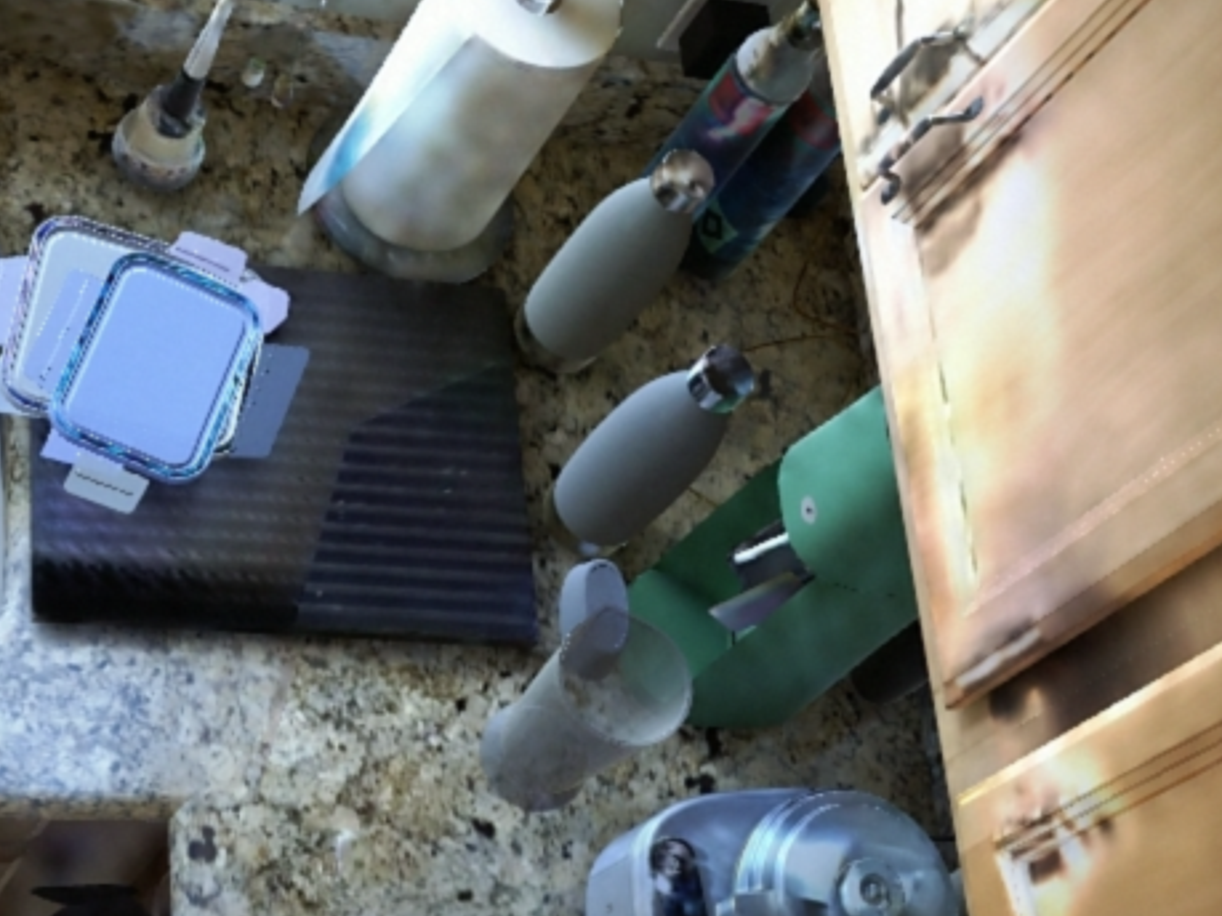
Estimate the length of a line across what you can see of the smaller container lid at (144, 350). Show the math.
Actual size ≈ 15.6 cm
Edges: (53, 304), (236, 396)
Size in the image = √((236 − 53)² + (396 − 304)²) = 205 px
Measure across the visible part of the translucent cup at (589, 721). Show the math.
Actual size ≈ 8.8 cm
Edges: (540, 672), (626, 758)
Size in the image = √((626 − 540)² + (758 − 672)²) = 122 px
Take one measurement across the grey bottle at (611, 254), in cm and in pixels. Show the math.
Actual size ≈ 8.2 cm
Edges: (578, 226), (657, 292)
Size in the image = √((657 − 578)² + (292 − 226)²) = 103 px
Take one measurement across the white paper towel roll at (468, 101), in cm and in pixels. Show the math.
Actual size ≈ 14.0 cm
Edges: (388, 58), (545, 143)
Size in the image = √((545 − 388)² + (143 − 58)²) = 179 px
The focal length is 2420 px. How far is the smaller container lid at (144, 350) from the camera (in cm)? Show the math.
Depth = focal length × actual size / size in the image = 2420 × 15.6 / 205 = 184.2 cm
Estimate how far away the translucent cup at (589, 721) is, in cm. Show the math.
Depth = focal length × actual size / size in the image = 2420 × 8.8 / 122 = 174.6 cm
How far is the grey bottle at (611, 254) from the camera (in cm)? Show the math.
Depth = focal length × actual size / size in the image = 2420 × 8.2 / 103 = 192.7 cm
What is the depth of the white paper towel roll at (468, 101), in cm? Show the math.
Depth = focal length × actual size / size in the image = 2420 × 14.0 / 179 = 189.3 cm
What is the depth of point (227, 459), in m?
1.873
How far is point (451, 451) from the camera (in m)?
1.949
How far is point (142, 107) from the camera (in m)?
1.927
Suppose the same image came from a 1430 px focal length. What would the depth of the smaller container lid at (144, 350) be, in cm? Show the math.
Depth = focal length × actual size / size in the image = 1430 × 15.6 / 205 = 108.8 cm
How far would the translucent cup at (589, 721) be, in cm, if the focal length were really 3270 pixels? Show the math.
Depth = focal length × actual size / size in the image = 3270 × 8.8 / 122 = 235.9 cm
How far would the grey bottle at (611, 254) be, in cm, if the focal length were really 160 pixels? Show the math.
Depth = focal length × actual size / size in the image = 160 × 8.2 / 103 = 12.7 cm
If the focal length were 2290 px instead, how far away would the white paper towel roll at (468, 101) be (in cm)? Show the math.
Depth = focal length × actual size / size in the image = 2290 × 14.0 / 179 = 179.1 cm
